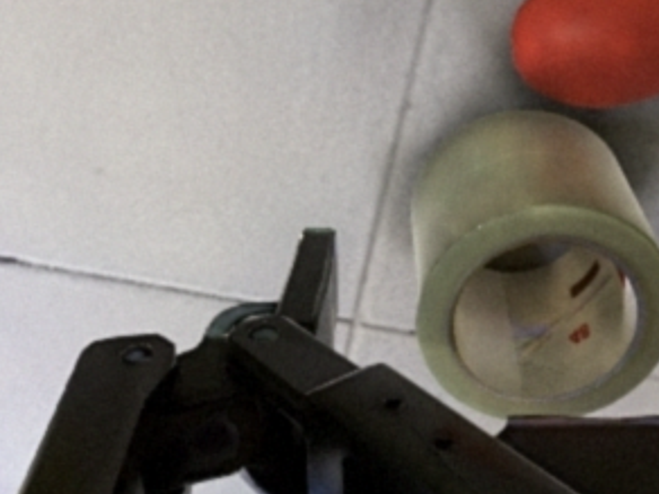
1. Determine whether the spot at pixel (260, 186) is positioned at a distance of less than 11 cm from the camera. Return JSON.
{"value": false}
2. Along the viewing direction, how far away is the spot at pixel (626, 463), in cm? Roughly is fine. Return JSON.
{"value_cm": 9}
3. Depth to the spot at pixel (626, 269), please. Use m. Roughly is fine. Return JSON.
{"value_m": 0.14}
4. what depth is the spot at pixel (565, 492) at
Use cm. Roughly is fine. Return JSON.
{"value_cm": 8}
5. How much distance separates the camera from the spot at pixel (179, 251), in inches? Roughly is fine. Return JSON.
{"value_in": 8}
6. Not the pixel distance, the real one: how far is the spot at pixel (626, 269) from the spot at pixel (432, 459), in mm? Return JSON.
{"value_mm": 74}
